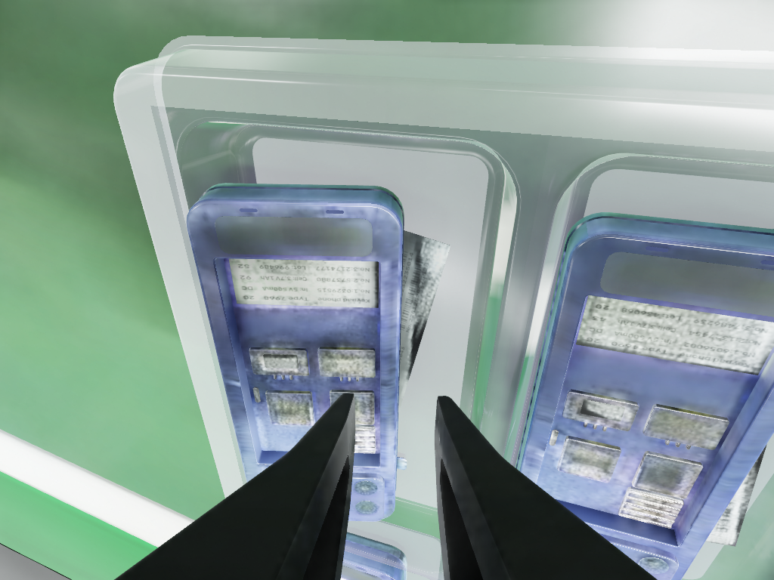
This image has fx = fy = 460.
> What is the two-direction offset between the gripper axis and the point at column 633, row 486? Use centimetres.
7.1 centimetres right, then 3.4 centimetres down.
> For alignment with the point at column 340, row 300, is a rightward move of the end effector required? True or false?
False.
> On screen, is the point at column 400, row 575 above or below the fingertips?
Below.
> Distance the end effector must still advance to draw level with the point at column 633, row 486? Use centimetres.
0.9 centimetres.
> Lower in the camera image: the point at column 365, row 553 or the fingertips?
The point at column 365, row 553.
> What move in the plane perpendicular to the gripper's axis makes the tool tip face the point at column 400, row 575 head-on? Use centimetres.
0.3 centimetres right, then 12.1 centimetres down.
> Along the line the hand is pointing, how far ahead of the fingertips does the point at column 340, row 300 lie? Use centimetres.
2.6 centimetres.
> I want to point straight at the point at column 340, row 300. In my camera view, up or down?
Up.
